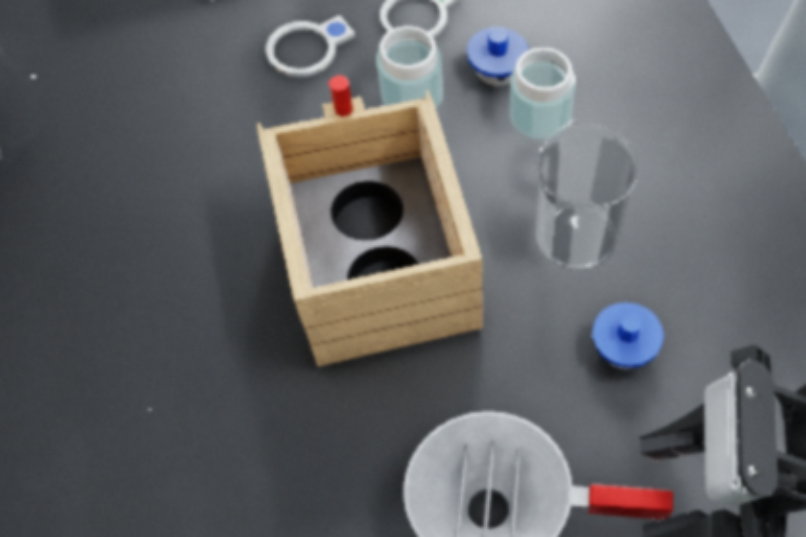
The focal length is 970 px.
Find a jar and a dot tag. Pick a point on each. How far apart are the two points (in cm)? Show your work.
Jar: at (553, 104), depth ≈ 80.6 cm
Dot tag: at (336, 35), depth ≈ 87.8 cm
Gap across the image ≈ 21.2 cm
Depth gap = 87.8 - 80.6 = 7.2 cm
Distance = sqrt(gap across the image^2 + depth gap^2) = sqrt(21.2^2 + 7.2^2) = 22.4 cm
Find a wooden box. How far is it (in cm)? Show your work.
Position in the image: (369, 219)
Edges: (349, 115), (403, 346)
Size in the image = sqrt((403 - 349)^2 + (346 - 115)^2) = 237 px
Actual size ≈ 17.9 cm
Depth = focal length * actual size / size in the image = 970 * 17.9 / 237 = 73.3 cm
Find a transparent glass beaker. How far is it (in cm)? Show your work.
Position in the image: (568, 162)
Edges: (558, 264), (600, 124)
Size in the image = sqrt((600 - 558)^2 + (264 - 124)^2) = 146 px
Actual size ≈ 11.3 cm
Depth = focal length * actual size / size in the image = 970 * 11.3 / 146 = 75.1 cm
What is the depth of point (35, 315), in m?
0.76
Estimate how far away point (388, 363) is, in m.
0.75
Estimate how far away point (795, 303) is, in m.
0.79
